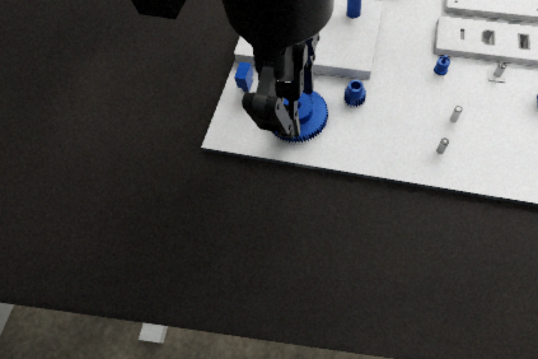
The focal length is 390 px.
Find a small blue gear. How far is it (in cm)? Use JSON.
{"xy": [354, 87], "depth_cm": 39.3}
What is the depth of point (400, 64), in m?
0.421
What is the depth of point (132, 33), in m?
0.471
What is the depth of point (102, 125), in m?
0.410
